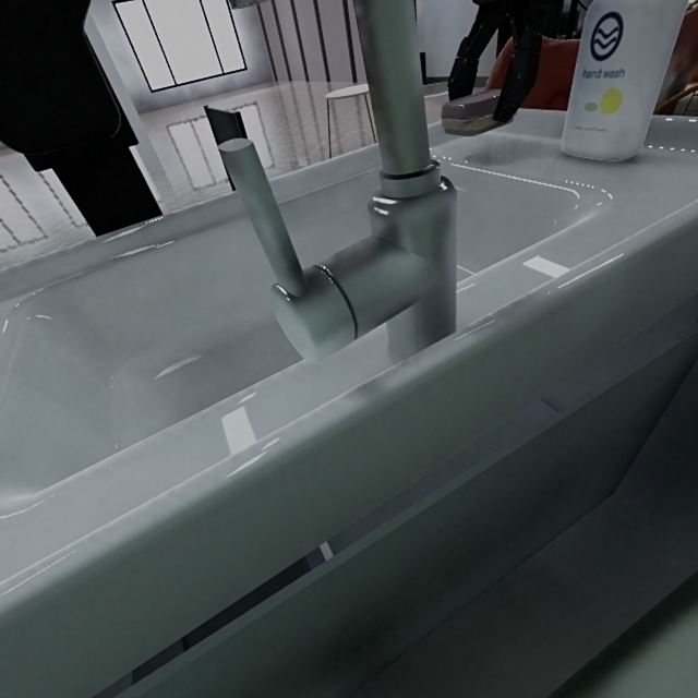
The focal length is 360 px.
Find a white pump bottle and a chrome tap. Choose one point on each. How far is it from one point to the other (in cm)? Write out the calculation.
White pump bottle: pixel (614, 132), depth ≈ 41.6 cm
Chrome tap: pixel (404, 233), depth ≈ 17.2 cm
Offset in the image plane ≈ 33.9 cm
Depth offset = 41.6 − 17.2 = 24.4 cm
Straight-line distance = √(offset in the image plane² + depth offset²) = √(33.9² + 24.4²) = 41.8 cm
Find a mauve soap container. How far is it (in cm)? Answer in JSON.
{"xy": [467, 107], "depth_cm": 47.7}
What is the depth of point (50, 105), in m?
0.543
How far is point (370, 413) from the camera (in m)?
0.153
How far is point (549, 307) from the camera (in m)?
0.182
